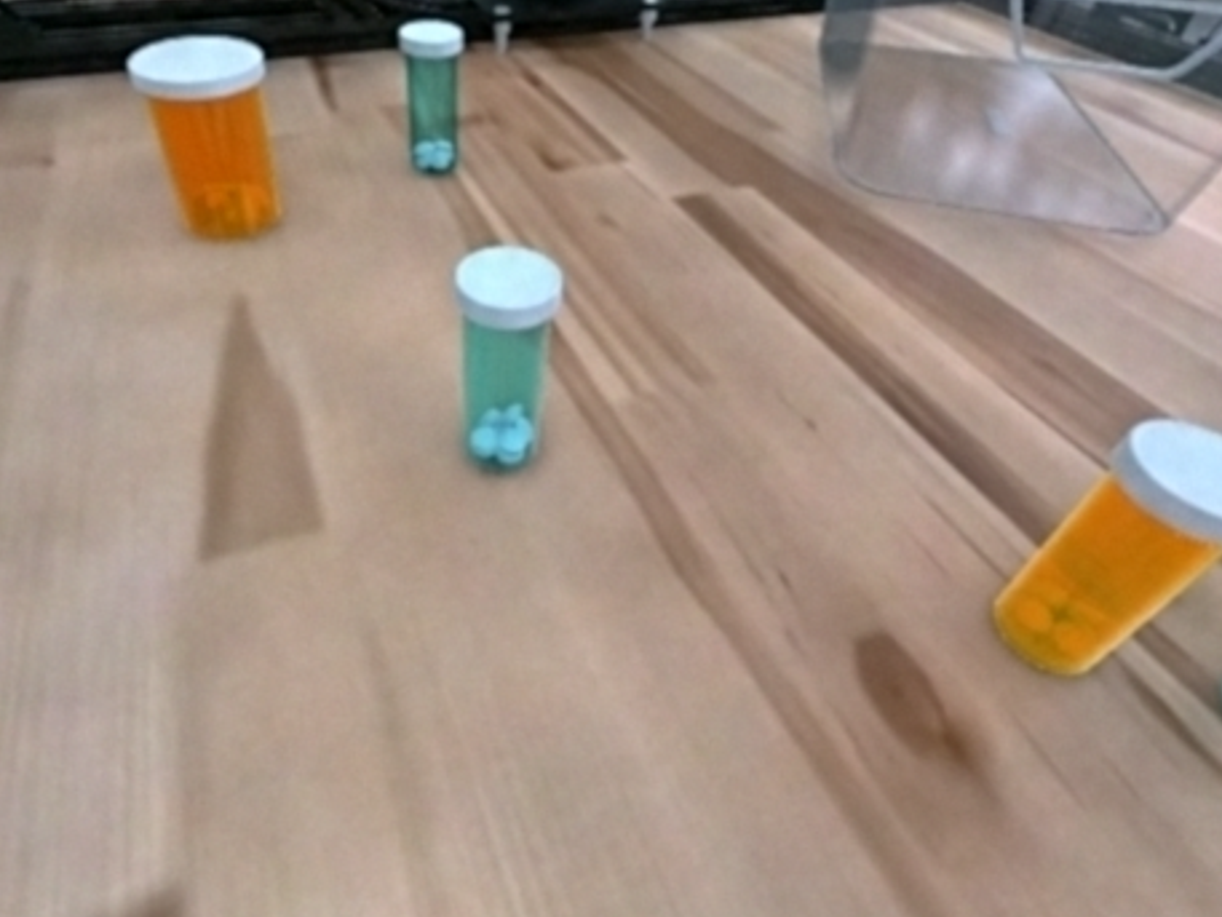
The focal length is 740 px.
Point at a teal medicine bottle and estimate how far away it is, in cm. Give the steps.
Position in the image: (517, 383)
Edge pixels: (463, 392), (542, 397)
Span in pixels = √((542 - 463)² + (397 - 392)²) = 79 px
Real span ≈ 2.1 cm
Depth = focal length × real span / span in pixels = 740 × 2.1 / 79 = 19.7 cm
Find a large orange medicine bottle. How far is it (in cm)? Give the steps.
Position in the image: (207, 159)
Edge pixels: (203, 99), (226, 240)
Span in pixels = √((226 - 203)² + (240 - 99)²) = 143 px
Real span ≈ 5.7 cm
Depth = focal length × real span / span in pixels = 740 × 5.7 / 143 = 29.5 cm
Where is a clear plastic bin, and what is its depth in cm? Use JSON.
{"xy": [931, 65], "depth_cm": 30.2}
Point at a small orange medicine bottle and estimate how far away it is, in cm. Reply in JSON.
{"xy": [1111, 589], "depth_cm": 15.4}
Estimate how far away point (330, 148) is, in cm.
36.5
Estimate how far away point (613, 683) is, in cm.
16.9
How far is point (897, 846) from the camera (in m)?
0.15
